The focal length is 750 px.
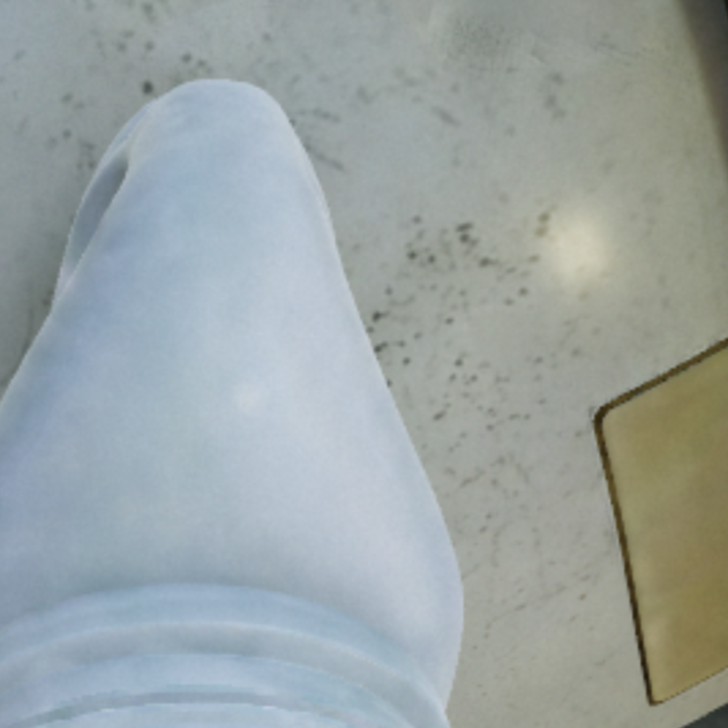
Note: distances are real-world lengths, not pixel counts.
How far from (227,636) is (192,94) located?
102 millimetres

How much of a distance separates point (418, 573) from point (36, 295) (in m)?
0.216

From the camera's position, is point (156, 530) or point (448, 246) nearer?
point (156, 530)

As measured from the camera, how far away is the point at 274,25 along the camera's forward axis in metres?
0.241

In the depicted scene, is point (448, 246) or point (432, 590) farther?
point (448, 246)

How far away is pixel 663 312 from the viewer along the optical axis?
31.1 cm

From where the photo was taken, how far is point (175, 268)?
0.302ft

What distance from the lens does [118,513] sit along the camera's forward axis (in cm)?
8.3

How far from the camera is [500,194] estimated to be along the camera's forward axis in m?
0.280

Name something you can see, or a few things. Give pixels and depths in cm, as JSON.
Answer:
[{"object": "yellowish rectangular panel", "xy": [696, 560], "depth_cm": 36.7}]

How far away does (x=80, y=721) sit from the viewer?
6.7 centimetres

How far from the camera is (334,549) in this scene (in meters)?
0.090

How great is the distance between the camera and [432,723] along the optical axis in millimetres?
91

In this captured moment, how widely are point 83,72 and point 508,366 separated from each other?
20.1 cm

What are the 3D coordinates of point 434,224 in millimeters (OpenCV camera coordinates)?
(27, -52, 281)

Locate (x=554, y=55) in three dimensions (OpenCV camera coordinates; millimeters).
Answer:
(75, -113, 262)

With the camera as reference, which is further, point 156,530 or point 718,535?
point 718,535

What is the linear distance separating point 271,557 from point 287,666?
0.043 feet
